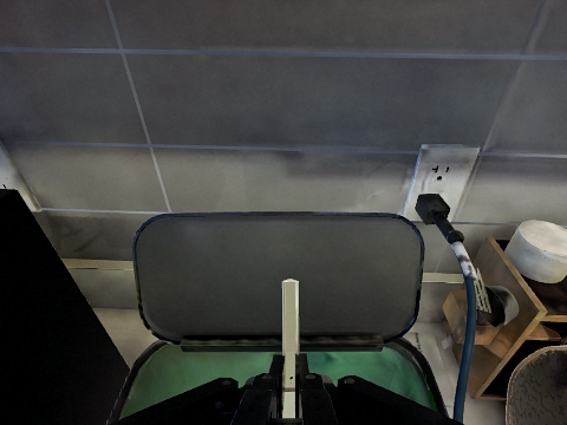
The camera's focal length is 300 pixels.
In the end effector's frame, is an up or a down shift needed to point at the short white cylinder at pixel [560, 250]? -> up
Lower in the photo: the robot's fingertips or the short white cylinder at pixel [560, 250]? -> the robot's fingertips
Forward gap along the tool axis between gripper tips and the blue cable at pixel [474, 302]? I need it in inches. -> 3.4 in
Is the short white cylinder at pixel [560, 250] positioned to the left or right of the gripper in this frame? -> right
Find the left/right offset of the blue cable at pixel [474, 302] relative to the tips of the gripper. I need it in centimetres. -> right 16.9 cm
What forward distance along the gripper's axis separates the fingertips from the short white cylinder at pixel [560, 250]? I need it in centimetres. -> 12.5 cm
